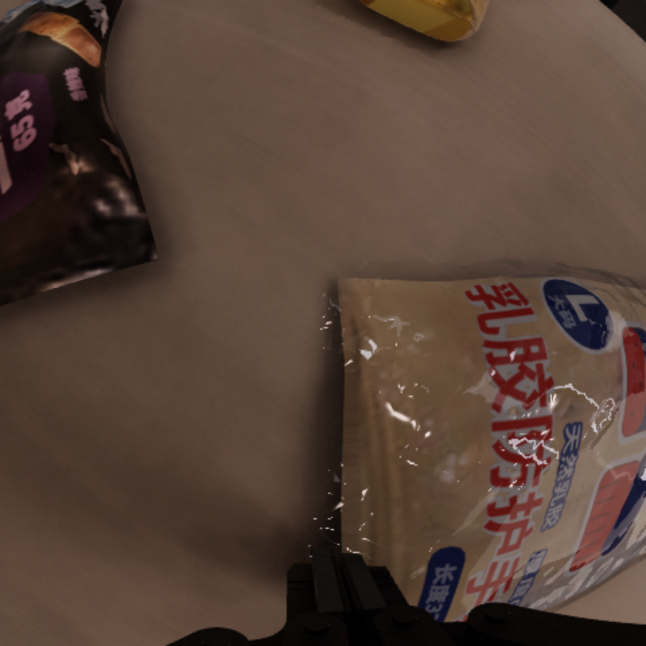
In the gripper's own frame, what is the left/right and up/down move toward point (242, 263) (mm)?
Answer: left by 28; up by 97
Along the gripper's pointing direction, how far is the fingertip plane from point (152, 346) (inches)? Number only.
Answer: 0.5
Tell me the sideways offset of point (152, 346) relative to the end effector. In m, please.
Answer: left by 0.056
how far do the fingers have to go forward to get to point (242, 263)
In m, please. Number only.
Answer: 0.014
